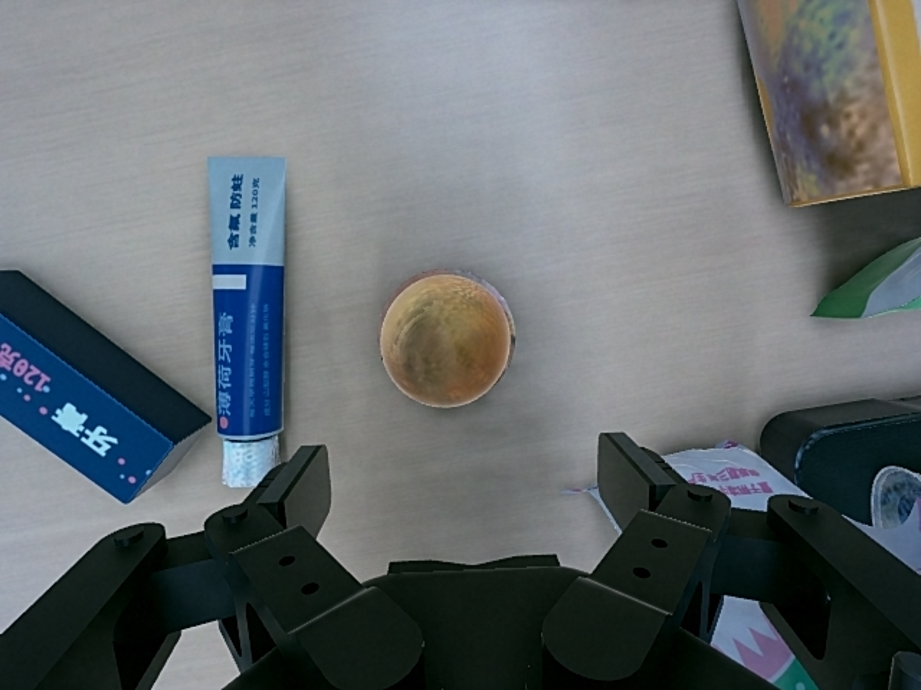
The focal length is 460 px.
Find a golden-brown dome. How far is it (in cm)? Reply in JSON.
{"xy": [436, 327], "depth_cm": 22.0}
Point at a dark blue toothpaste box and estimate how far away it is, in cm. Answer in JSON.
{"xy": [91, 377], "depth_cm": 24.5}
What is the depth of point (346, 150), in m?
0.259
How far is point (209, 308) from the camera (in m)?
0.277
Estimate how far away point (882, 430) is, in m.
0.281
